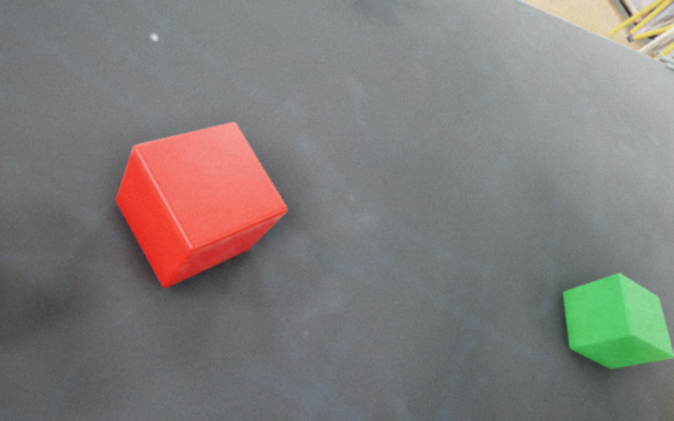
- Can you tell me whether the green cube at pixel (619, 311) or the red cube at pixel (190, 217) is closer to the camera?
- Going with the red cube.
- how wide the red cube at pixel (190, 217) is?
- 40mm, roughly.
- Q: distance between the red cube at pixel (190, 217) and the green cube at pixel (619, 311)?
- The distance is about 186mm.
